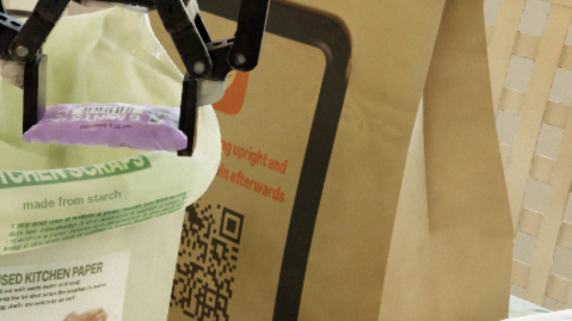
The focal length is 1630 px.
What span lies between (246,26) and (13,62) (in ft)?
0.359

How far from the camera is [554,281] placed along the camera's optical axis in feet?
6.130

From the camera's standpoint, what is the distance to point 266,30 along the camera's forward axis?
106.3 cm

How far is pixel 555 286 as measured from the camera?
1868 mm

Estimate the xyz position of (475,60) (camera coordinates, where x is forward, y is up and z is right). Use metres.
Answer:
(1.029, 0.063, 0.120)

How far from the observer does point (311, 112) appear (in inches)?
40.98

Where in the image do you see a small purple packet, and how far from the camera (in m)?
(124, 128), 0.742 m

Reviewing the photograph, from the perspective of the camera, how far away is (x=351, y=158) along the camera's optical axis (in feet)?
3.350

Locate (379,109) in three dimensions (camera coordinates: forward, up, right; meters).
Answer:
(1.006, 0.032, 0.057)

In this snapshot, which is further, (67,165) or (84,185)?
(67,165)

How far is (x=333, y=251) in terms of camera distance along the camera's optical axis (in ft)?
3.395

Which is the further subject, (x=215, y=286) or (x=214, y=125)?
(x=215, y=286)

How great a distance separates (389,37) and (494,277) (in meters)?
0.205

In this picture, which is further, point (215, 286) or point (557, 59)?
point (557, 59)

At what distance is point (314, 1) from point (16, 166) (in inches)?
8.55

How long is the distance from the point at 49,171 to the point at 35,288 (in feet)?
0.206

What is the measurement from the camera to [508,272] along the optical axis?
1116mm

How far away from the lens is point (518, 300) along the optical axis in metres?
1.292
